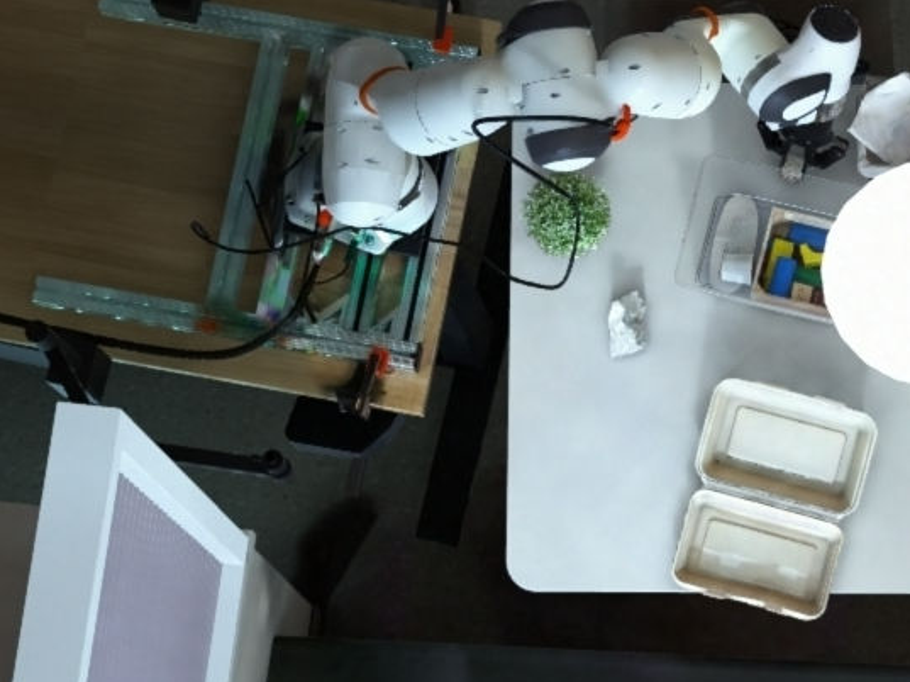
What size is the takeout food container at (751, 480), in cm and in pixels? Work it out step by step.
Physical size ≈ 30.7 cm
Edges: (745, 601), (800, 393)
Apparent size = √((800 − 745)² + (601 − 393)²) = 215 px
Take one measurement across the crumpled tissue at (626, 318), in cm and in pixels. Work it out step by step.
Physical size ≈ 8.4 cm
Edges: (625, 296), (629, 352)
Apparent size = √((629 − 625)² + (352 − 296)²) = 56 px
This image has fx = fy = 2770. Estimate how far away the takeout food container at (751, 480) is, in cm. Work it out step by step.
Depth = focal length × physical size ÷ apparent size = 2770 × 30.7 ÷ 215 = 395.5 cm
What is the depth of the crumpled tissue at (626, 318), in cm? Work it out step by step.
Depth = focal length × physical size ÷ apparent size = 2770 × 8.4 ÷ 56 = 415.5 cm
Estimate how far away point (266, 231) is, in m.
4.009
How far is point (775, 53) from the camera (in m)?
3.767
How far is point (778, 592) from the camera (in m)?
3.981
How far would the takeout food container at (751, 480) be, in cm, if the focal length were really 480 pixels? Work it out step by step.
Depth = focal length × physical size ÷ apparent size = 480 × 30.7 ÷ 215 = 68.5 cm
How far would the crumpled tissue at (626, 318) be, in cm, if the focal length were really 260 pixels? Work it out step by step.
Depth = focal length × physical size ÷ apparent size = 260 × 8.4 ÷ 56 = 39.0 cm
